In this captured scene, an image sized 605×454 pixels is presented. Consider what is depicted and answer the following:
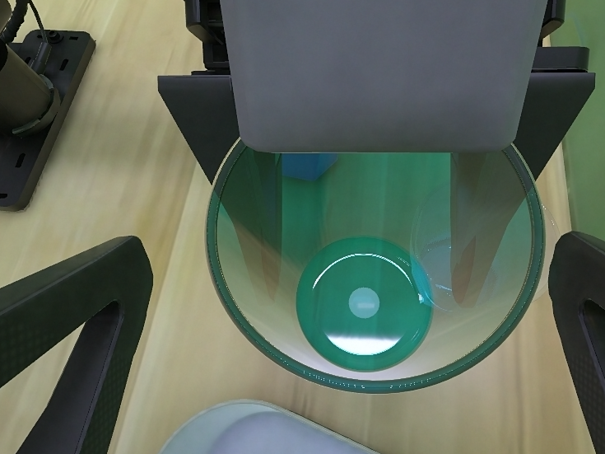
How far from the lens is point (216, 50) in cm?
13.1

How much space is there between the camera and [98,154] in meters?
0.393

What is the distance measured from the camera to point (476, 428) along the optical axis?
26.7 cm

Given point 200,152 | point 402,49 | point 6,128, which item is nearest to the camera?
point 402,49

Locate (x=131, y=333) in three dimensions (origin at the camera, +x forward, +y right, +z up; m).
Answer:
(0.089, -0.036, -0.023)

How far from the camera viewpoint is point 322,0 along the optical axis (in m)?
0.038

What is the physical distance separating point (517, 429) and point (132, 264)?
28.3 centimetres

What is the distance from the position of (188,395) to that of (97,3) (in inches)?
17.04

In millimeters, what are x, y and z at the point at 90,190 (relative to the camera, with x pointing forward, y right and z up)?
(379, -187, 32)

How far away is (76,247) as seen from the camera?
1.177 ft

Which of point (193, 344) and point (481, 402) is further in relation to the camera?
point (193, 344)

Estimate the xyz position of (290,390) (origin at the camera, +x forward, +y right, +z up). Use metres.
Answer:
(0.293, -0.008, -0.117)

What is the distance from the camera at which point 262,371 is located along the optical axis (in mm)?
300

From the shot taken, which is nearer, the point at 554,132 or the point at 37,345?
the point at 37,345

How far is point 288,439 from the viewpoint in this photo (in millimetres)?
278

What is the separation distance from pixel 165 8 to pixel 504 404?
500 millimetres

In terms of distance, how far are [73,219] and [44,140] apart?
8.4 cm

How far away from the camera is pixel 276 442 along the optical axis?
27.8 centimetres

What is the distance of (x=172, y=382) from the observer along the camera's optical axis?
306 millimetres

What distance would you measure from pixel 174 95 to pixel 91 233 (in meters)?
0.291

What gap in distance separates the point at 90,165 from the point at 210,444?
267 mm

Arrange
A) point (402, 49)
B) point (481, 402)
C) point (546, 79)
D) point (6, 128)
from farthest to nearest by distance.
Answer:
point (6, 128)
point (481, 402)
point (546, 79)
point (402, 49)

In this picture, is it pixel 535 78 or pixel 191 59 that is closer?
pixel 535 78
